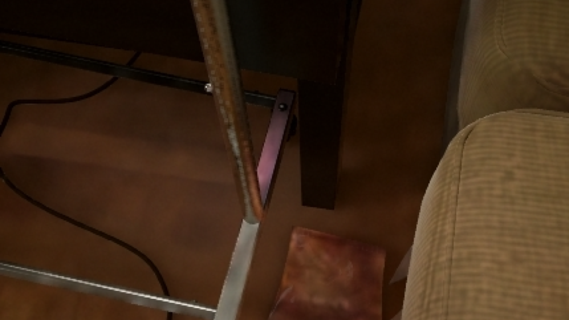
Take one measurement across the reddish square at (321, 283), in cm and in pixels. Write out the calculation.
Real span ≈ 13.2 cm
Edge pixels: (282, 276), (381, 296)
Span in pixels = √((381 − 282)² + (296 − 276)²) = 101 px
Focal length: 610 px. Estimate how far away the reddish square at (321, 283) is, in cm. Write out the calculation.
Distance from the camera = focal length × real span / span in pixels = 610 × 13.2 / 101 = 79.7 cm
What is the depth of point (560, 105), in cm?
42.0
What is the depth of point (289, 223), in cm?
86.2
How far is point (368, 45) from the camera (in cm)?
97.4
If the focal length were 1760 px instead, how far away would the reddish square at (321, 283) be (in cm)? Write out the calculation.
Distance from the camera = focal length × real span / span in pixels = 1760 × 13.2 / 101 = 230.0 cm
